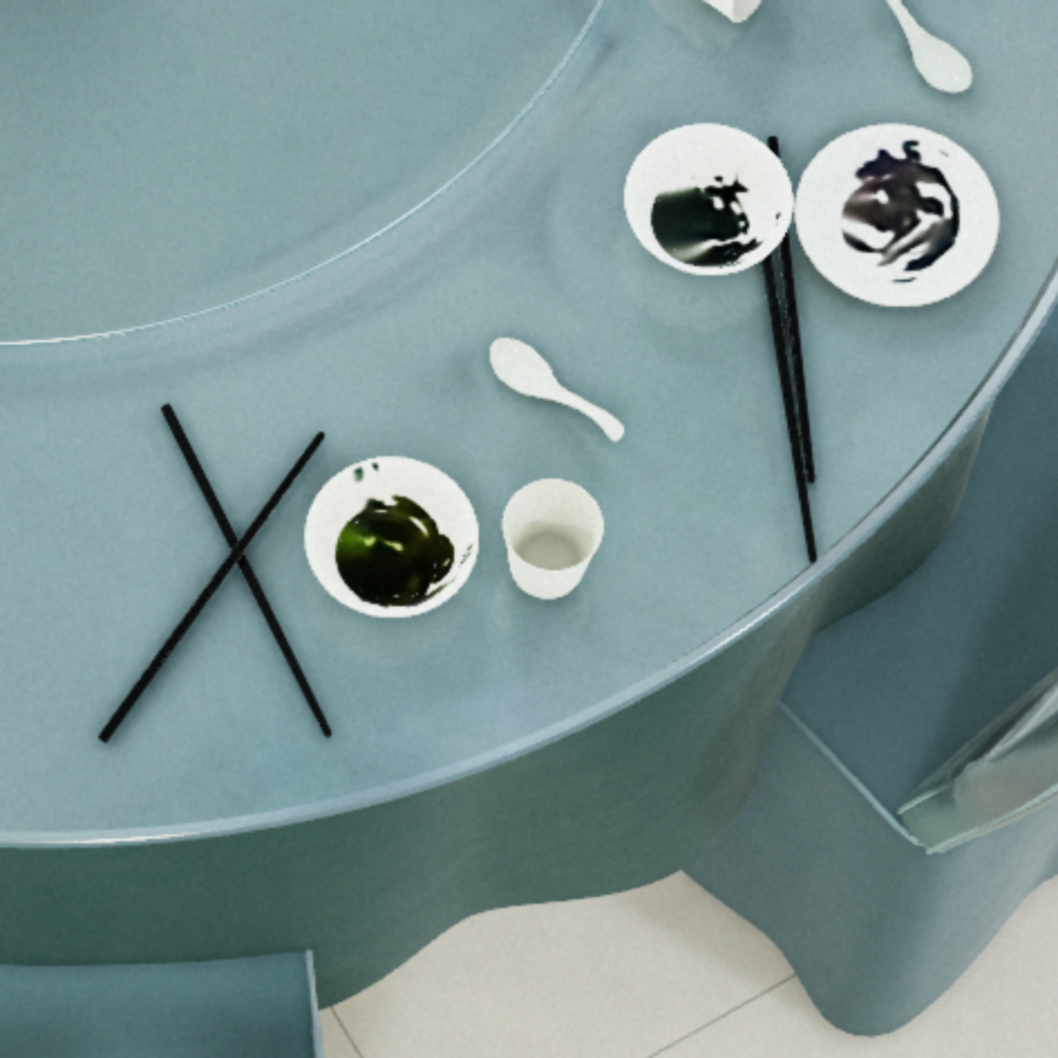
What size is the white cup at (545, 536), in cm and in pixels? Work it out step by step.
Physical size ≈ 8.1 cm
Edge pixels: (520, 585), (574, 484)
Size in pixels = sqrt((574 - 520)^2 + (585 - 484)^2) = 115 px
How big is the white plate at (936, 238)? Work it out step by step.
Physical size ≈ 14.2 cm
Edge pixels: (794, 215), (997, 215)
Size in pixels = 997 - 794 = 203 px
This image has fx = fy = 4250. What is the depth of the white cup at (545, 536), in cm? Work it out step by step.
Depth = focal length * physical size / size in pixels = 4250 * 8.1 / 115 = 299.3 cm
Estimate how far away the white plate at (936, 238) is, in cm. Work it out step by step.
Depth = focal length * physical size / size in pixels = 4250 * 14.2 / 203 = 297.3 cm
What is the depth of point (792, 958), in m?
3.585
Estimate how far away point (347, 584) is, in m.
2.895
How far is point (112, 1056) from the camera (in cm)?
310.7
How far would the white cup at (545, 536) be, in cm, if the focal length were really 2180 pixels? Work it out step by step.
Depth = focal length * physical size / size in pixels = 2180 * 8.1 / 115 = 153.5 cm
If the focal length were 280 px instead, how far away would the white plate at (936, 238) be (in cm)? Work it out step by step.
Depth = focal length * physical size / size in pixels = 280 * 14.2 / 203 = 19.6 cm
